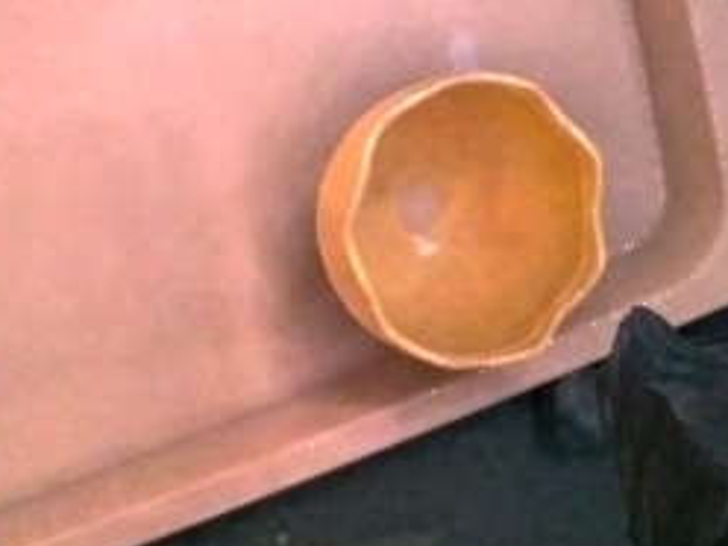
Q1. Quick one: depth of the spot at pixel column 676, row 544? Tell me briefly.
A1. The spot at pixel column 676, row 544 sits about 5.0 inches away.

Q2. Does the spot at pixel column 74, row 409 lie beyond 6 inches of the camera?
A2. Yes.

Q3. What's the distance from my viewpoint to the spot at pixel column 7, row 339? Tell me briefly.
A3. Approximately 8.8 inches.

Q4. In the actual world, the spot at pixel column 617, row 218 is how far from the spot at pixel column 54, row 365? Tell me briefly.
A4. My estimate is 3.8 inches.

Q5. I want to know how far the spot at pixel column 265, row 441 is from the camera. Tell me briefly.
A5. Looks like 8.9 inches.

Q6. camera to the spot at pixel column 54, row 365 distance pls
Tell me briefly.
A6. Maybe 8.9 inches.

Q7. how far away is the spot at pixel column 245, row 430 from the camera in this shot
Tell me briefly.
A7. I'd say 9.0 inches.

